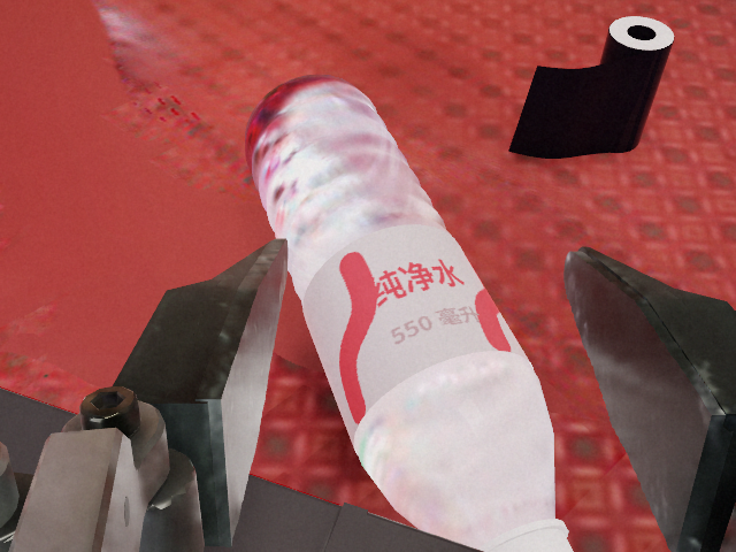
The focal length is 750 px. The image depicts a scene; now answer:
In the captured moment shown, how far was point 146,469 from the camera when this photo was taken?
0.068m

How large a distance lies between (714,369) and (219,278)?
0.065 metres

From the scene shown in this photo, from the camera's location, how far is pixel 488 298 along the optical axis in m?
0.245

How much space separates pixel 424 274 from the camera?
23.7 cm

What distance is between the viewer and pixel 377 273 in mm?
239

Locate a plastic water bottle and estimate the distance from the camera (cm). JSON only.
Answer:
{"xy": [478, 481], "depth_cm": 20.3}

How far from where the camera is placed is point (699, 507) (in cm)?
8.3

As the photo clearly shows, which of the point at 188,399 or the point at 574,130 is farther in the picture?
the point at 574,130

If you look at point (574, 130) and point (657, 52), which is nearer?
point (657, 52)

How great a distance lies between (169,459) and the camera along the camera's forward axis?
75mm

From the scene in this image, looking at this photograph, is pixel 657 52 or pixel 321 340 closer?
pixel 321 340

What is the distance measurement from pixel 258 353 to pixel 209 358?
0.018 metres

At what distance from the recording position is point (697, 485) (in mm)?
81

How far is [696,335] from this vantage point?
9.2cm

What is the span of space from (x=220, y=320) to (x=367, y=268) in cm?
14.9

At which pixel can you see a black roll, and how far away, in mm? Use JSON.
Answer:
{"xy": [620, 82], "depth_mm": 338}

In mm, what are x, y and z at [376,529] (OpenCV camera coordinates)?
(2, 49, 144)

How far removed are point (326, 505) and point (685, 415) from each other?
0.084m

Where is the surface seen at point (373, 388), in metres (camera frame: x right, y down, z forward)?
(0.002, 0.033, 0.221)
